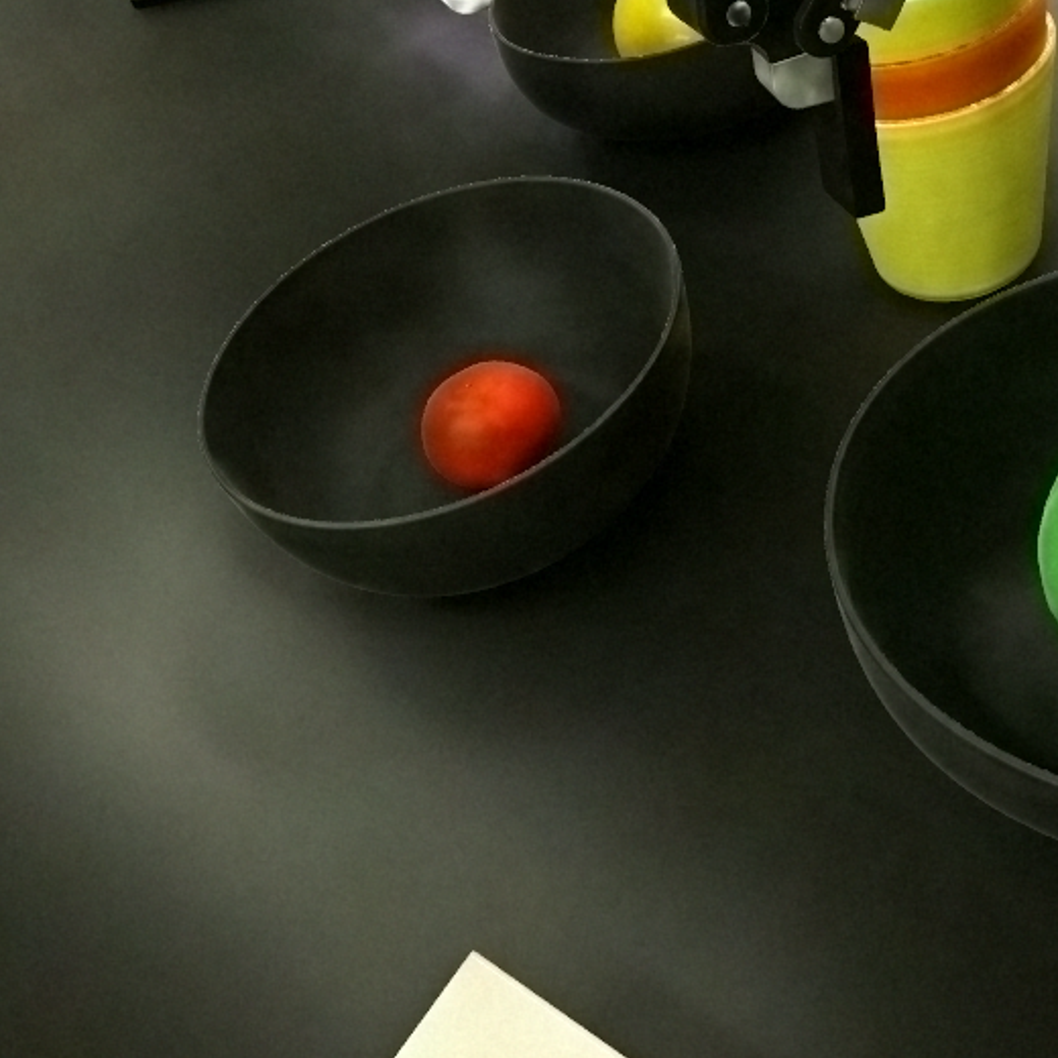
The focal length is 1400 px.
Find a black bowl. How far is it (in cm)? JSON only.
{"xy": [312, 369], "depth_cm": 52.0}
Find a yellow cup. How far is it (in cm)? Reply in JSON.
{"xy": [949, 163], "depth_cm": 43.2}
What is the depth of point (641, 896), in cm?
36.6
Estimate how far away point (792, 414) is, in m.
0.473
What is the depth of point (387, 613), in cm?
46.9
